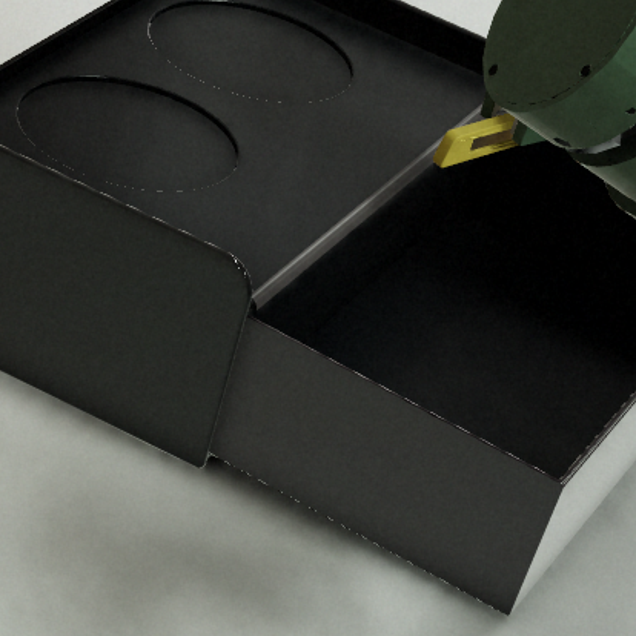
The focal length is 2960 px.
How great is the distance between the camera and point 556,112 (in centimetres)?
80.6

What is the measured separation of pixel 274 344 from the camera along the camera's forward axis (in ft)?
3.28

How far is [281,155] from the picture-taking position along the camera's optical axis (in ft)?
3.58

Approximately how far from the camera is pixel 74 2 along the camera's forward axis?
1322 millimetres

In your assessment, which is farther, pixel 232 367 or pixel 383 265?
pixel 383 265

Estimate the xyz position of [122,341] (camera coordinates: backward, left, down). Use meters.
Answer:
(-1.024, 0.068, 0.008)

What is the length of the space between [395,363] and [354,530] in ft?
0.37

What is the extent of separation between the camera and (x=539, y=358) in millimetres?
1145

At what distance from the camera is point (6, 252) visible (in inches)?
40.60

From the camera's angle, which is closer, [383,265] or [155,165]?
[155,165]

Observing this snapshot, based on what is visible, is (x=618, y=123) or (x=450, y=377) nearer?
(x=618, y=123)

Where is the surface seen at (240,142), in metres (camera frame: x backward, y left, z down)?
(-1.093, 0.029, -0.065)

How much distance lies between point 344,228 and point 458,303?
0.12m

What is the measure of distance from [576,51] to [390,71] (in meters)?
0.37

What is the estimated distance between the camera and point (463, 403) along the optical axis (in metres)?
1.10

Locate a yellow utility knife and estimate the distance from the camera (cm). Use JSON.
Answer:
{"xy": [458, 139], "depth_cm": 105.4}

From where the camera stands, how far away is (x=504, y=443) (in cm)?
108.8

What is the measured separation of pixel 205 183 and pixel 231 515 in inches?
5.00
